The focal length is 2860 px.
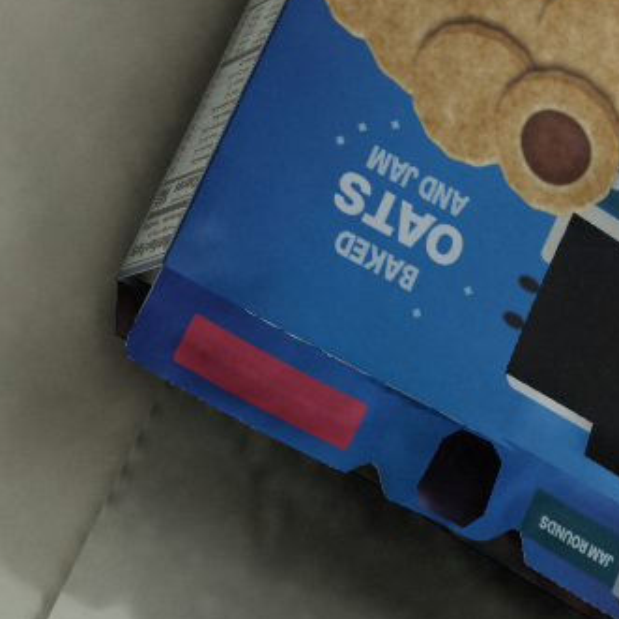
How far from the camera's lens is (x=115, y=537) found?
75.2cm

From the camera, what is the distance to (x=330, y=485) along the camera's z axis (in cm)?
77.5

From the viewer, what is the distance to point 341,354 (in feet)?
2.421

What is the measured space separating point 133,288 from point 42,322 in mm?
27

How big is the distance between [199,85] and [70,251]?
0.059m

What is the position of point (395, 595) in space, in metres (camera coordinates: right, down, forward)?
(0.023, 0.078, 0.779)

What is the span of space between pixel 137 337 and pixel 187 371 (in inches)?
0.62

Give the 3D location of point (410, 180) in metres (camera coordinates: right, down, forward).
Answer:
(0.026, -0.034, 0.749)

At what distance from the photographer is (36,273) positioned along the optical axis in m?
0.753

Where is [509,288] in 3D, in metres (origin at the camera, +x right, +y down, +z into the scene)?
(0.053, -0.005, 0.756)

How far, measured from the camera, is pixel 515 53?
2.505 ft

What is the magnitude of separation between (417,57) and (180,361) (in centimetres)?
10.4

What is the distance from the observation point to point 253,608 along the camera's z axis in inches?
30.06

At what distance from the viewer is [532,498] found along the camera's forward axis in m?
0.753

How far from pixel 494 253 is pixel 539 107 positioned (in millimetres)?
42

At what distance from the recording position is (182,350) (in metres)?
0.727

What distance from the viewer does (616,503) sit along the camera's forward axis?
2.495 ft
